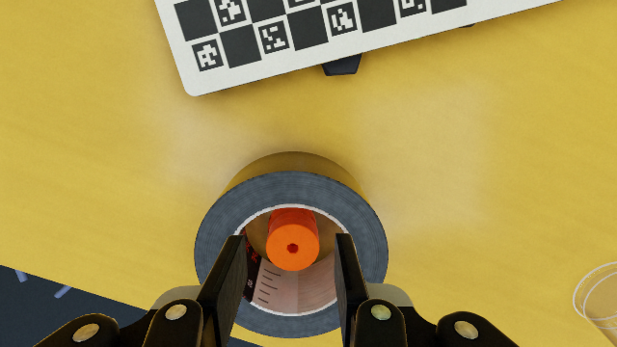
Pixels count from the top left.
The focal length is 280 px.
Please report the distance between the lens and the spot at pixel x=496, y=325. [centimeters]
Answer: 25 cm.
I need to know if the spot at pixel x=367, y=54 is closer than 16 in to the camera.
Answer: Yes.
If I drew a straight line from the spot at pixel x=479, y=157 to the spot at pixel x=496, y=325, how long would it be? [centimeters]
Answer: 16 cm.
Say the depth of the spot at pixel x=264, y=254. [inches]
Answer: 9 in.
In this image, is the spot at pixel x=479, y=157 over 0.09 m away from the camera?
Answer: Yes.
